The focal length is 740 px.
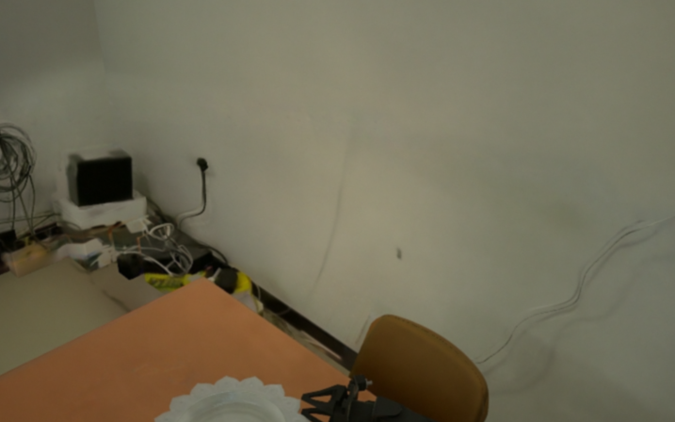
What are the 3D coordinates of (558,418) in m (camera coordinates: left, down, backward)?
(-0.662, 0.622, -2.225)

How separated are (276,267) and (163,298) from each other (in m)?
1.012

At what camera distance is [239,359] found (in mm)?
1874

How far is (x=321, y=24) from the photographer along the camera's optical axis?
2.369 m

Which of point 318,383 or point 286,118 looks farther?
point 286,118

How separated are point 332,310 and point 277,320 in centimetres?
33.1

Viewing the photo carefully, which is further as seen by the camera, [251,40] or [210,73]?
[210,73]

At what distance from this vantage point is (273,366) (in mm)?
1851

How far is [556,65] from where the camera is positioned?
5.958 feet

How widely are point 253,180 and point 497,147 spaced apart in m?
1.214

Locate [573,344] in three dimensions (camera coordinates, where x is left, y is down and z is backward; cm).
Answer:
(-66.3, 37.4, -208.3)

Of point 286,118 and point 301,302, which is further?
point 301,302

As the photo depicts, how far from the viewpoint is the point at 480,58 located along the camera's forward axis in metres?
1.972

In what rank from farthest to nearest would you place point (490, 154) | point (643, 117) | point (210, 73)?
point (210, 73) > point (490, 154) > point (643, 117)

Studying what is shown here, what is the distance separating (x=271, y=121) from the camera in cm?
274.5

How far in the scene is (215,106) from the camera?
9.791 feet

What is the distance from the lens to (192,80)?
3.037m

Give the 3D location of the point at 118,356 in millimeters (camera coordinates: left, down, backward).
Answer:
(553, 367, -1879)

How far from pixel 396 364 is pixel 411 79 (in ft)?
2.716

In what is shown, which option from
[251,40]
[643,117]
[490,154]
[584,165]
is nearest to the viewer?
[643,117]

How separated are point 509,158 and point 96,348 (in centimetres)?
119.7

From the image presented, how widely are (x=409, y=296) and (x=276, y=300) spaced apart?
81.2cm

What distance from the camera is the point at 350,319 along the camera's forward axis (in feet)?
9.262
